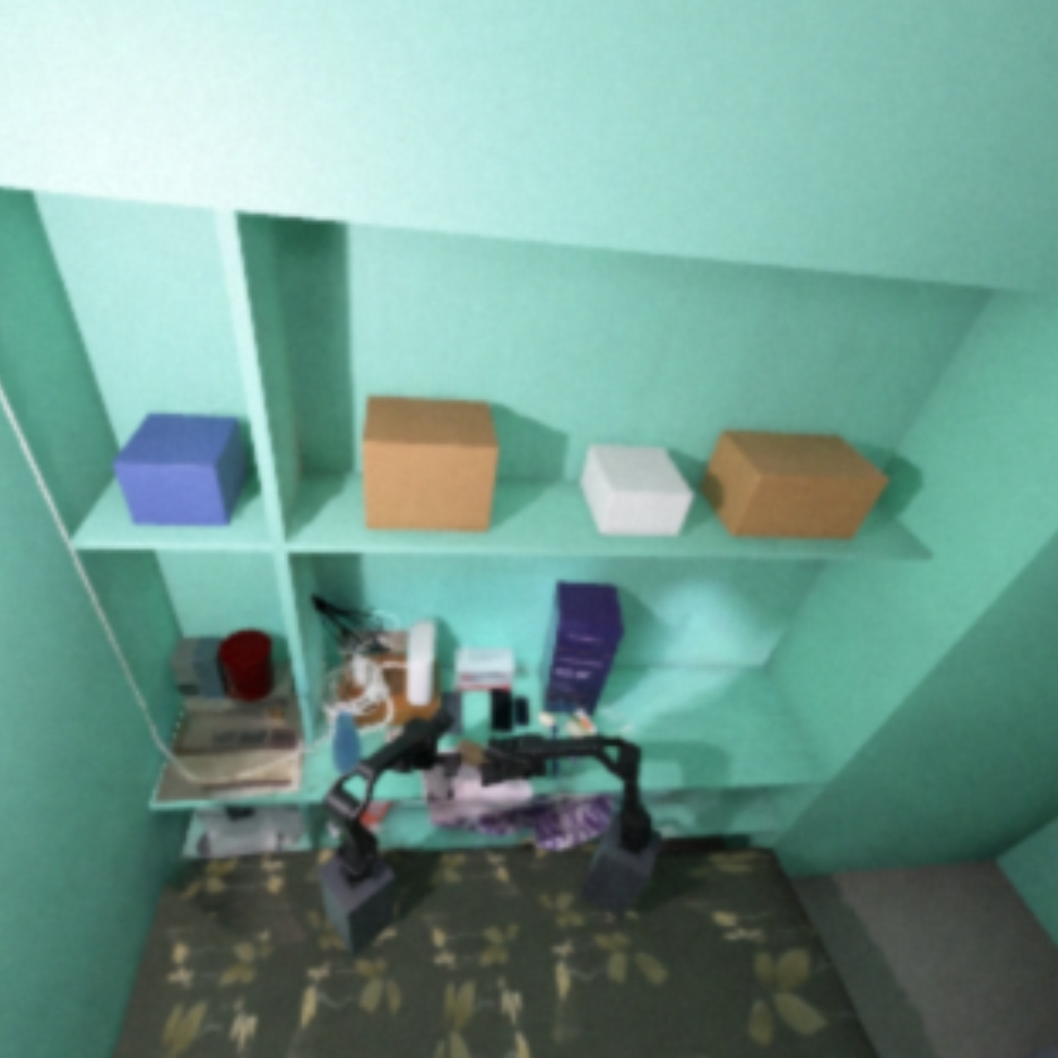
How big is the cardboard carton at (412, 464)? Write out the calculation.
Real size ≈ 27.6 cm
Endpoints: (362, 464), (495, 464)
Size in the image = 495 − 362 = 133 px
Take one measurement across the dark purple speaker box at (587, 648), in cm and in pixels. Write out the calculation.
Real size ≈ 22.0 cm
Endpoints: (546, 641), (613, 654)
Size in the image = √((613 − 546)² + (654 − 641)²) = 68 px
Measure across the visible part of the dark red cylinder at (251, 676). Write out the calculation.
Real size ≈ 21.8 cm
Endpoints: (240, 631), (257, 701)
Size in the image = √((257 − 240)² + (701 − 631)²) = 72 px
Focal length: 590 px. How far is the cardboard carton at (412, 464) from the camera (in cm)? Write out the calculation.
Distance from the camera = focal length × real size / size in the image = 590 × 27.6 / 133 = 122.4 cm
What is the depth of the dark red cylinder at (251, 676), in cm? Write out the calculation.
Distance from the camera = focal length × real size / size in the image = 590 × 21.8 / 72 = 178.6 cm
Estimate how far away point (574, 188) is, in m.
0.89
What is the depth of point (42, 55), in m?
0.73
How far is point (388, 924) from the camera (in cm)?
168.1
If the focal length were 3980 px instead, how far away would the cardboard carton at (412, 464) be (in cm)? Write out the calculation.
Distance from the camera = focal length × real size / size in the image = 3980 × 27.6 / 133 = 825.9 cm
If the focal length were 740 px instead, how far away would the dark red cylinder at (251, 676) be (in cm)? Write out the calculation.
Distance from the camera = focal length × real size / size in the image = 740 × 21.8 / 72 = 224.1 cm
